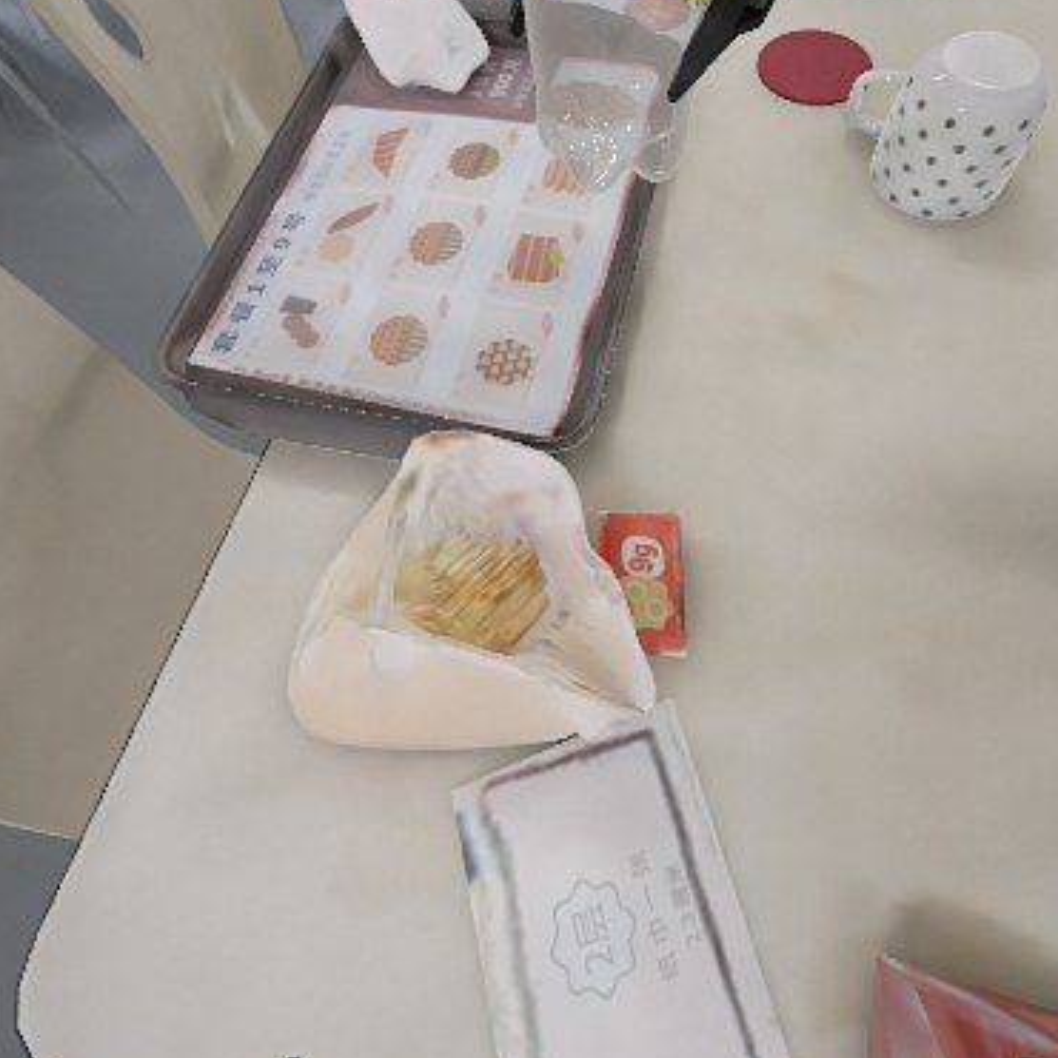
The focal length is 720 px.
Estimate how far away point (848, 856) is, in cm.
34.2
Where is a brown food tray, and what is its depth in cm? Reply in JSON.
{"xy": [198, 386], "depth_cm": 44.8}
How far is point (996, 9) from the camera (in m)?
0.60
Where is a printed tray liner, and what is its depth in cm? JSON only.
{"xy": [423, 229], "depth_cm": 51.2}
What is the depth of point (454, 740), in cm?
36.2
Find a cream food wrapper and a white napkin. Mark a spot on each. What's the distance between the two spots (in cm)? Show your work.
Cream food wrapper: pixel (440, 691), depth ≈ 33.1 cm
White napkin: pixel (392, 35), depth ≈ 56.7 cm
Difference across the image ≈ 47.1 cm
Depth difference = 56.7 - 33.1 = 23.6 cm
Total distance = sqrt(difference across the image^2 + depth difference^2) = sqrt(47.1^2 + 23.6^2) = 52.7 cm
